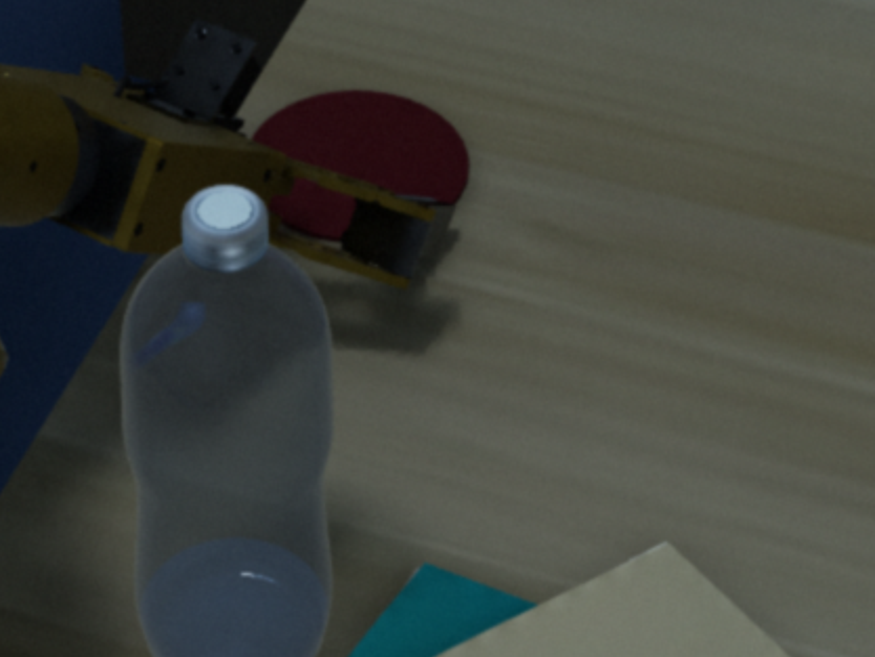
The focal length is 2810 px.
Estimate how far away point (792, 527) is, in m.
1.034
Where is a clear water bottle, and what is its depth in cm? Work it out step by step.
Pixel: (191, 418)
Edge pixels: (132, 471), (325, 471)
Size in the image = 325 - 132 = 193 px
True size ~ 6.3 cm
Distance from the camera = focal length * true size / size in the image = 2810 * 6.3 / 193 = 91.7 cm
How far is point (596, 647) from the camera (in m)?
0.961
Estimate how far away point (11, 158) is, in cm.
89.9
